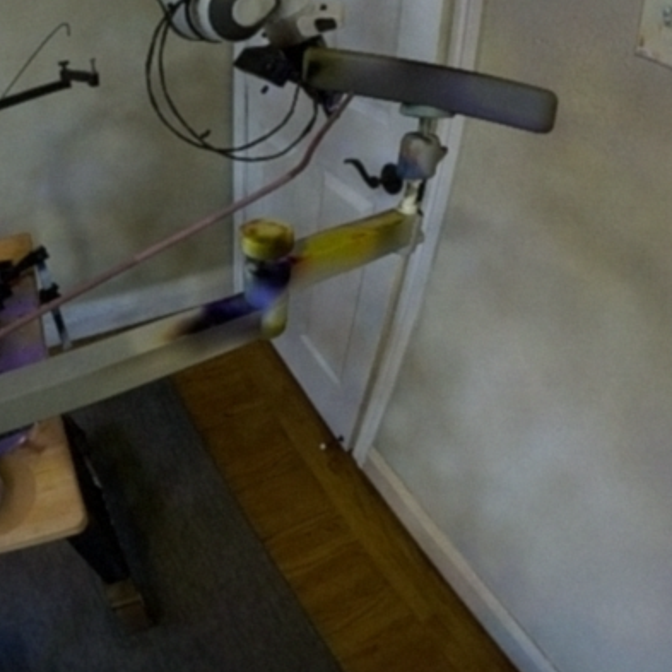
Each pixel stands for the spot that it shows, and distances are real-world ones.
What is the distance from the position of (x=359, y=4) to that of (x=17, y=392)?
91.5 centimetres

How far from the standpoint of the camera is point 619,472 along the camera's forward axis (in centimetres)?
66.2

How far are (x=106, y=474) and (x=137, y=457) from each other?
4.51 inches

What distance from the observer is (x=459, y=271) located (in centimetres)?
85.0

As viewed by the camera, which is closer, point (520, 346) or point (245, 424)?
point (520, 346)

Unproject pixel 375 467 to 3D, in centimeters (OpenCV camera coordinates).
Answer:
(12.6, 39.8, 134.7)

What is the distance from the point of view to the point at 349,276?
1.13 m

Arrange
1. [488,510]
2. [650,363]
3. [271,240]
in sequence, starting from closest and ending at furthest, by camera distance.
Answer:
[271,240], [650,363], [488,510]

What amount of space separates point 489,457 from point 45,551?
1.17m

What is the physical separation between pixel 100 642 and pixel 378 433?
95.1 centimetres

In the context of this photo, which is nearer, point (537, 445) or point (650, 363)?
point (650, 363)

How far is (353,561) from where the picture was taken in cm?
119.9

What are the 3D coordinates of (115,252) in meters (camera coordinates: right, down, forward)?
(-0.789, -0.287, 1.481)

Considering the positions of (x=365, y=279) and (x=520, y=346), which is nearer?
(x=520, y=346)

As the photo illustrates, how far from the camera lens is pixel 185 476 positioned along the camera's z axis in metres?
1.30

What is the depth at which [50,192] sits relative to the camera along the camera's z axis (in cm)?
119.4

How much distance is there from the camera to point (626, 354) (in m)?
0.60

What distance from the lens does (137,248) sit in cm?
152.7

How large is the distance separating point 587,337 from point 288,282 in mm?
595

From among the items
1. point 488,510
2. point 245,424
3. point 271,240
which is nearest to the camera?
point 271,240

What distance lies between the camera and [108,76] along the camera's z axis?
107.0 centimetres

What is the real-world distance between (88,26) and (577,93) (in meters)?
1.25

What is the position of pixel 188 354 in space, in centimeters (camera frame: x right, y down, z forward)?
(-7.8, 1.1, 23.5)
